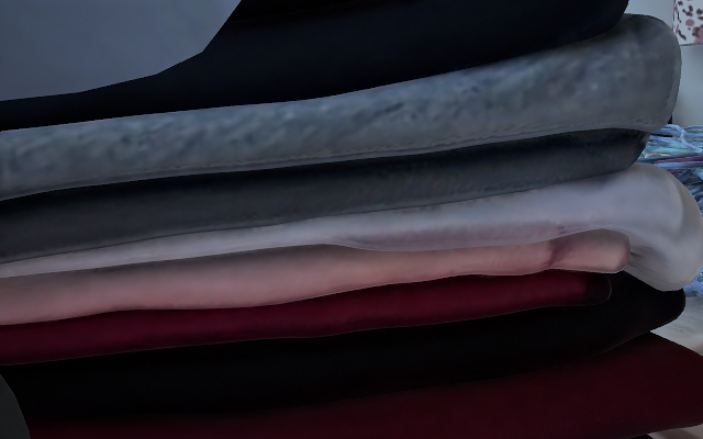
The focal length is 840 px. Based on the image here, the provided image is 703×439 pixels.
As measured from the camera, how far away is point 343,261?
0.682ft

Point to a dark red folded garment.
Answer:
(145,327)

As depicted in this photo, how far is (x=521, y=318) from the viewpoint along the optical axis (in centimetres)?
23.7

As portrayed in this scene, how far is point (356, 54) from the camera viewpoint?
0.183 metres

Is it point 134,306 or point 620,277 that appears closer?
point 134,306

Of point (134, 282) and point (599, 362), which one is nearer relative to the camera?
point (134, 282)

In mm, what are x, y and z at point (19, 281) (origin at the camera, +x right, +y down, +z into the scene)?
(-77, 14, 194)

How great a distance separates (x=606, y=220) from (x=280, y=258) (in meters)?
0.085

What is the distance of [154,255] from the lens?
18.9 centimetres

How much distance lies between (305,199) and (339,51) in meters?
0.034

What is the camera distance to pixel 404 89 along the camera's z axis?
18.3cm

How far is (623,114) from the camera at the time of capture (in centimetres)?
20.9

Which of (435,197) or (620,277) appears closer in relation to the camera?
(435,197)

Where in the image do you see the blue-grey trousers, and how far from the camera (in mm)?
[626,72], 203 mm

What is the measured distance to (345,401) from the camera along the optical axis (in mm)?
219

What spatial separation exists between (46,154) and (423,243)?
92 mm

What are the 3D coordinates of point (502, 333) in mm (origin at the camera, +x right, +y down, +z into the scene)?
(42, 32, 233)

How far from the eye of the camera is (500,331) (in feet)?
0.765

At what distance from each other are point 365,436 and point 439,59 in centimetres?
9.2
